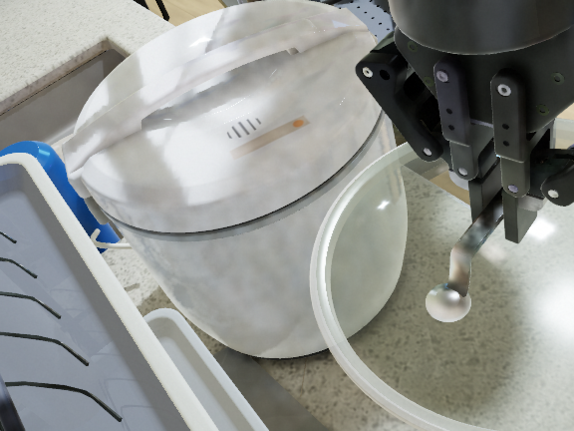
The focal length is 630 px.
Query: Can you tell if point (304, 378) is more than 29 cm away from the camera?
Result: yes
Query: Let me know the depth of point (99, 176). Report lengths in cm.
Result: approximately 47 cm
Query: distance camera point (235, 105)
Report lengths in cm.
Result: approximately 49 cm
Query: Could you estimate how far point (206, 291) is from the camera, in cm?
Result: approximately 51 cm
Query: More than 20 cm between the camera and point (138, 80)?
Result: yes
